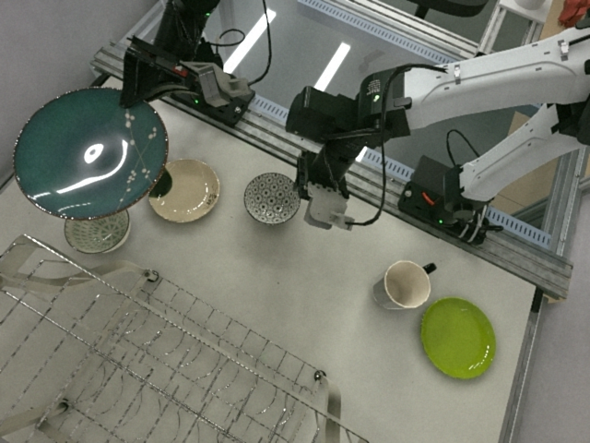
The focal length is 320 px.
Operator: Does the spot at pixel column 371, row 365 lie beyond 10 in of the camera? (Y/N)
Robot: Y
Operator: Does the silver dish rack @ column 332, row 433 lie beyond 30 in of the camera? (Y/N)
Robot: N
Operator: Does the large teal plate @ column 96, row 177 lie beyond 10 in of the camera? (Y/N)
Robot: Y
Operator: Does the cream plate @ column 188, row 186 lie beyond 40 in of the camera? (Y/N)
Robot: N
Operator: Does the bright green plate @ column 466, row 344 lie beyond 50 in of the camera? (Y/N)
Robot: N
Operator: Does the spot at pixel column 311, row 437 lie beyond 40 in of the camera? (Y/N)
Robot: N
